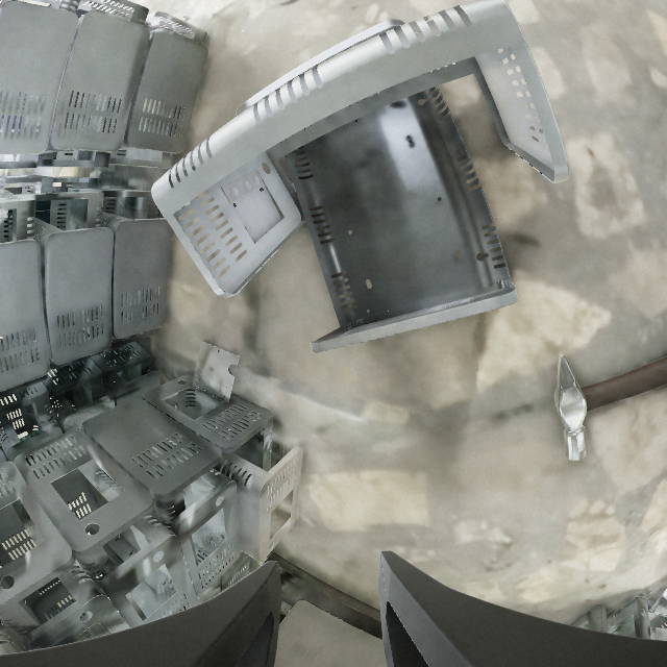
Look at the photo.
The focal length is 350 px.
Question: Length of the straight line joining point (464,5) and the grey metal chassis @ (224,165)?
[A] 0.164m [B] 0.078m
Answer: [A]

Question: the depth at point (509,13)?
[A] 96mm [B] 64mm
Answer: [A]

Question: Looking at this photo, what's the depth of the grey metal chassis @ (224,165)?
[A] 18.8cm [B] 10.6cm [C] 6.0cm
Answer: [A]

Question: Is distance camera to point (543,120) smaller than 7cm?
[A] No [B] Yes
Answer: [A]

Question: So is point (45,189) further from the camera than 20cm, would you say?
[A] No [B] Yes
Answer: [B]

